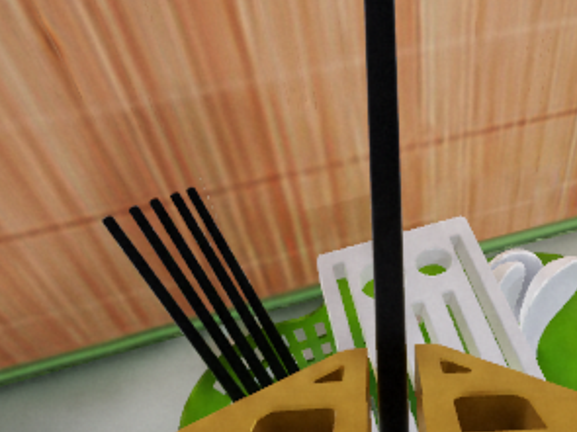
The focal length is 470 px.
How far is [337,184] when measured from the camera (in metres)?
0.341

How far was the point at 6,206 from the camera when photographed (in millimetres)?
328

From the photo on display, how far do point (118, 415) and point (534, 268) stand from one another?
0.325m

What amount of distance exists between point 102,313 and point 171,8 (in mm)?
238

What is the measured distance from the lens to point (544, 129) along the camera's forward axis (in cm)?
32.4

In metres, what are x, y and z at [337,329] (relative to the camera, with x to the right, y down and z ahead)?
(0.023, 0.047, 0.199)

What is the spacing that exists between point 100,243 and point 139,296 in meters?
0.057

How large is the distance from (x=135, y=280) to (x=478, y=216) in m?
0.271

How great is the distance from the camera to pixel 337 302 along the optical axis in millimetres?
206

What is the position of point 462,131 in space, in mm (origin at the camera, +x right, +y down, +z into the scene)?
(129, -62, 321)

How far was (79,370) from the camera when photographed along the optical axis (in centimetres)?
42.6

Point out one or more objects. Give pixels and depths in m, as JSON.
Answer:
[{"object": "white spoon", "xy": [538, 302], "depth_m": 0.261}, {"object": "black chopstick", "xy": [388, 251], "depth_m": 0.076}]

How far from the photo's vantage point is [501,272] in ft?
0.739

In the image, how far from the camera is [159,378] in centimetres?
40.8

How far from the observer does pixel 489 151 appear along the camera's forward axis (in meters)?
0.333
